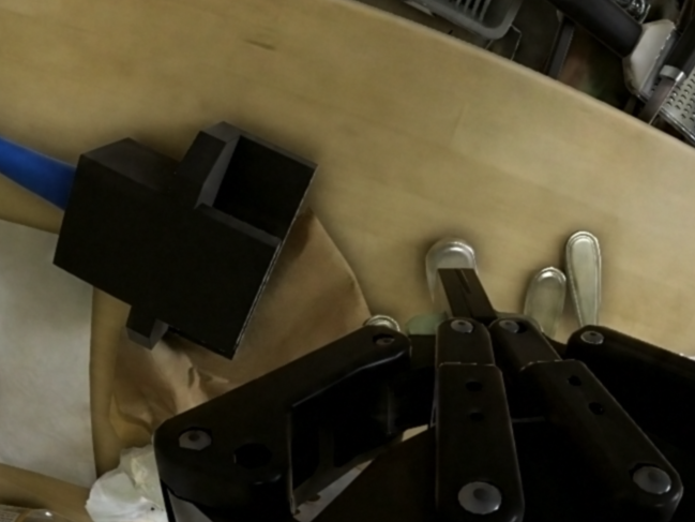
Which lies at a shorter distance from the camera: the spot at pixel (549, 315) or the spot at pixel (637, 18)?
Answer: The spot at pixel (549, 315).
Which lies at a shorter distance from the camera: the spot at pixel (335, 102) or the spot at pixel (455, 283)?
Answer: The spot at pixel (455, 283).
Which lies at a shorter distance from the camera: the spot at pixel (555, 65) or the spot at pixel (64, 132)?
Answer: The spot at pixel (64, 132).
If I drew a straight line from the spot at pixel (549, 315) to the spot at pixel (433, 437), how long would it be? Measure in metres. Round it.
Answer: 0.18m.
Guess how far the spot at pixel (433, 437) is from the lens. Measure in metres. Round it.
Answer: 0.09m.
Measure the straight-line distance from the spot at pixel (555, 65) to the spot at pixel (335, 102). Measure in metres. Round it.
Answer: 0.20m.
